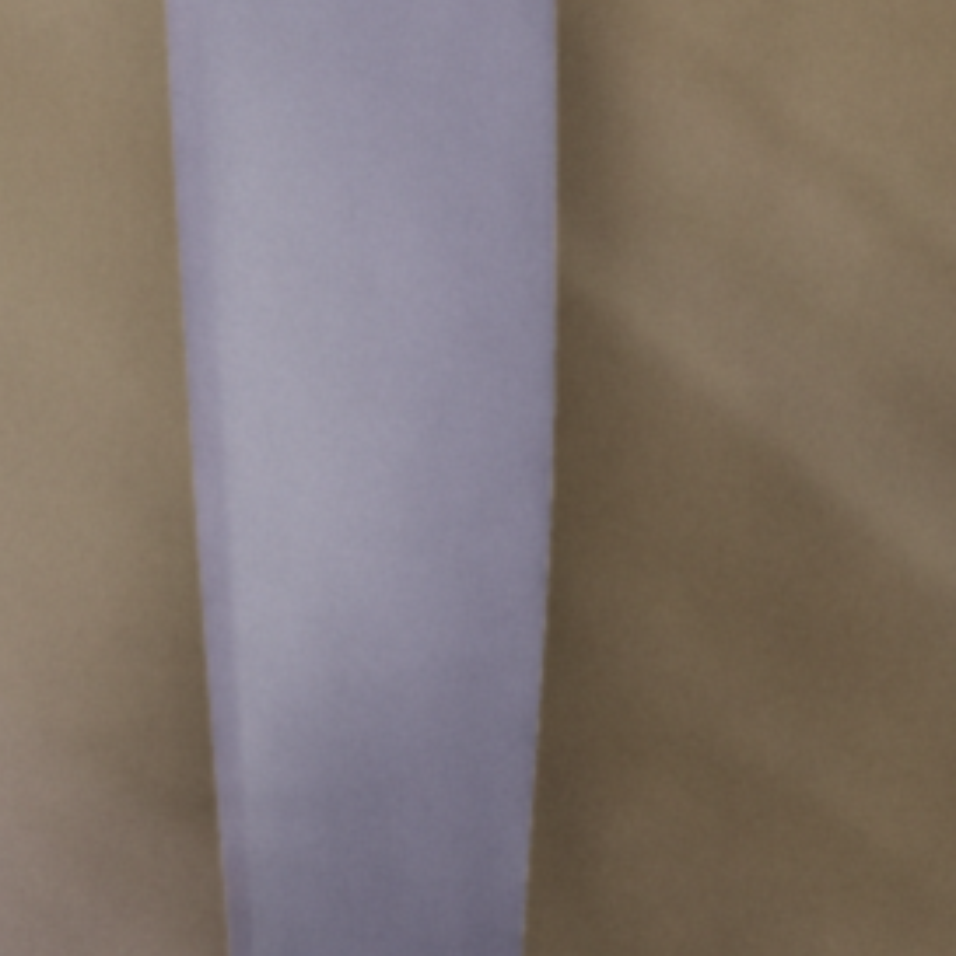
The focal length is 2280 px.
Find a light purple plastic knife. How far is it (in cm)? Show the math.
Pixel: (355, 912)
Opposite edges: (196, 528), (548, 528)
Size in the image = 548 - 196 = 352 px
Real size ≈ 1.8 cm
Depth = focal length · real size / size in the image = 2280 · 1.8 / 352 = 11.7 cm
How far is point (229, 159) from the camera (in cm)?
11.4
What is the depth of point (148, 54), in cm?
16.2
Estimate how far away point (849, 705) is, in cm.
16.4
